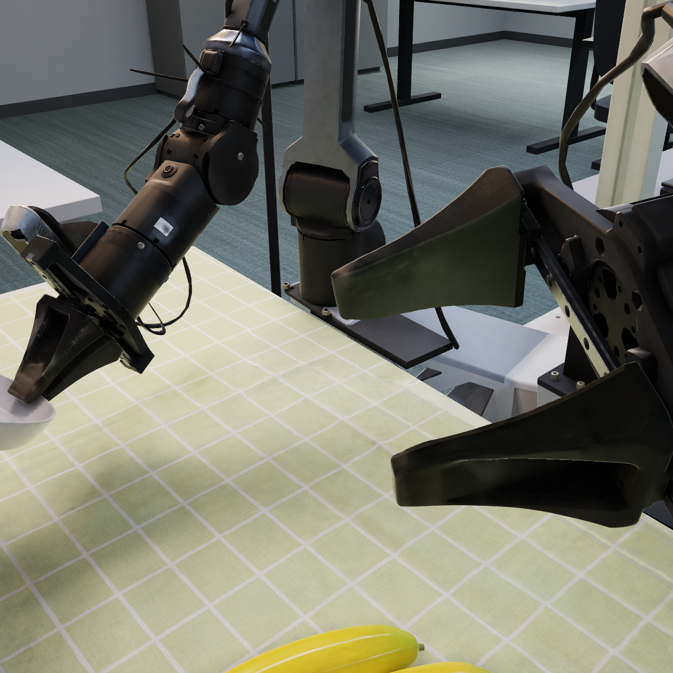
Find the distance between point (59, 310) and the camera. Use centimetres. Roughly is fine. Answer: 55 cm
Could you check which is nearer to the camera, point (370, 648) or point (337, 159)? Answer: point (370, 648)
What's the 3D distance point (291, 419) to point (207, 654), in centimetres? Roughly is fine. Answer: 24 cm
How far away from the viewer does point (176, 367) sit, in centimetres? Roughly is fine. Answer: 75 cm
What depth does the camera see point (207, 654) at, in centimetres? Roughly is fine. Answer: 46 cm
